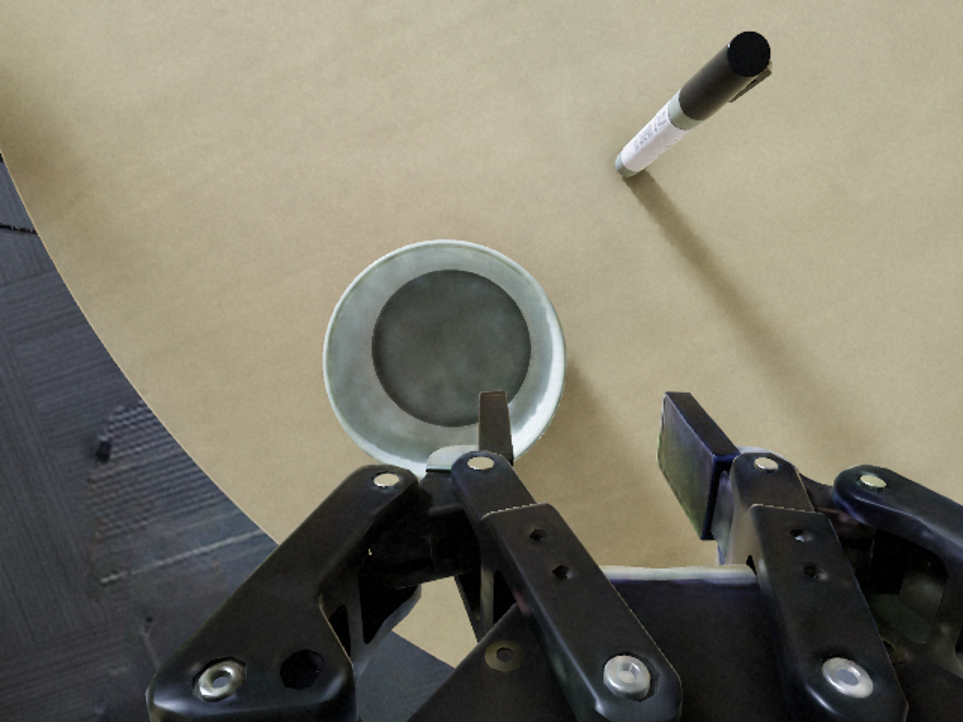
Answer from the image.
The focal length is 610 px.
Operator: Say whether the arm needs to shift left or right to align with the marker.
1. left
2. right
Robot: 2. right
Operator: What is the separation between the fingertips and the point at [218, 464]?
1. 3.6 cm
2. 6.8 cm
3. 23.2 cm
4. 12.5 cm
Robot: 3. 23.2 cm
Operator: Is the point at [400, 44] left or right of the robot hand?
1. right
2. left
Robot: 2. left
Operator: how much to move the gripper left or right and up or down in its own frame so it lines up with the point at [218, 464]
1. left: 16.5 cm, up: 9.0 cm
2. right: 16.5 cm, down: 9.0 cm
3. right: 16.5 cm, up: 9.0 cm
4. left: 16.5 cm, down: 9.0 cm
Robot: 4. left: 16.5 cm, down: 9.0 cm
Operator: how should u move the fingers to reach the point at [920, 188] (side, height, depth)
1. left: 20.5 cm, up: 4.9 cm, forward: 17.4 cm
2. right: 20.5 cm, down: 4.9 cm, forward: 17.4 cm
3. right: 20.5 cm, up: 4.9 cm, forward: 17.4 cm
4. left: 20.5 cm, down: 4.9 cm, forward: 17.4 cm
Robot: 3. right: 20.5 cm, up: 4.9 cm, forward: 17.4 cm
